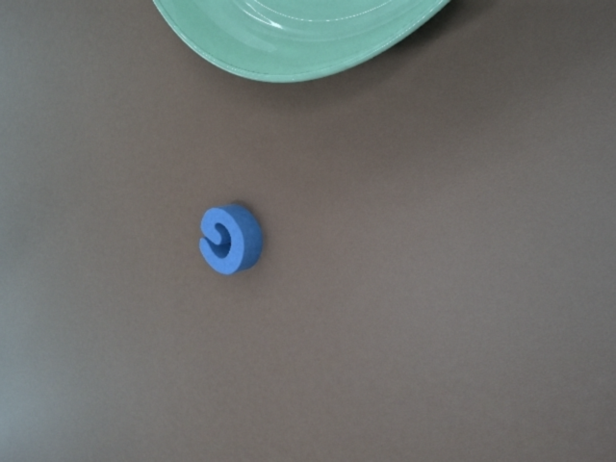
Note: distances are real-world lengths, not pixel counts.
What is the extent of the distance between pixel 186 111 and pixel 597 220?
0.19 m

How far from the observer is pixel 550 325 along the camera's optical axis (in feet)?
0.56

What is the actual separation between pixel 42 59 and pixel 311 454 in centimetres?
30.4

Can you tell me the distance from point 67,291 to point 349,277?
0.27m

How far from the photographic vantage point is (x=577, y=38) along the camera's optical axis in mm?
152

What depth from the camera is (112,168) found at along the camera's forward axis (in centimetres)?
33.1

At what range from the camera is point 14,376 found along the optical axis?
0.51m

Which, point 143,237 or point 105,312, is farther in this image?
point 105,312

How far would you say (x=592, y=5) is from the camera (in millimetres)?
148

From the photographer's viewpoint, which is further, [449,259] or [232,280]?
[232,280]

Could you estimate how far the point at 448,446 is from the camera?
203 millimetres

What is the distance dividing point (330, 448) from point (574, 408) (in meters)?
0.11

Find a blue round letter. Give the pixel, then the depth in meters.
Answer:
(245, 230), 0.245 meters

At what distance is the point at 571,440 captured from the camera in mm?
172

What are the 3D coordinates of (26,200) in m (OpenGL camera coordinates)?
(-0.218, 0.023, -0.424)

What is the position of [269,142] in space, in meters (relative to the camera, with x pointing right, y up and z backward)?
(-0.017, 0.038, -0.238)

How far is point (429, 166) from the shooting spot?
18.9 centimetres

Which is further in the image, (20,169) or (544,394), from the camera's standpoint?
(20,169)
